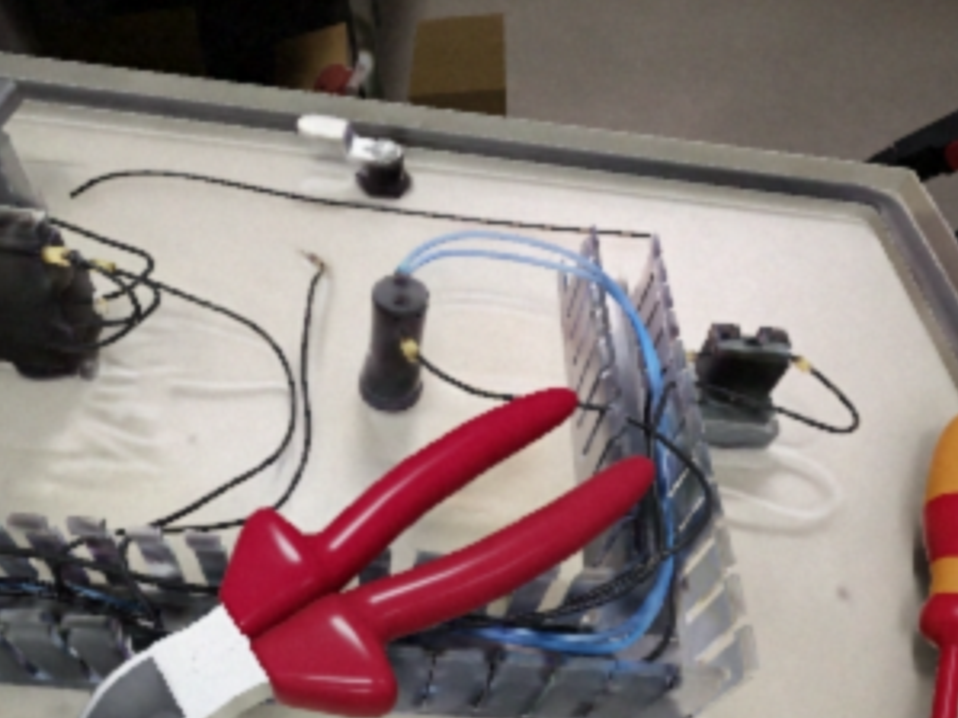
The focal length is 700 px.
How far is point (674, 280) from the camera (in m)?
0.339
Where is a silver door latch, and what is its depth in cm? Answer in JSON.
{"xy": [344, 133], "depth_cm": 34.0}
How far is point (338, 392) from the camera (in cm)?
27.6
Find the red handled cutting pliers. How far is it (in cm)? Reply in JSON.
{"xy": [315, 626], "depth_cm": 15.1}
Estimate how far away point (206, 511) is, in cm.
23.9
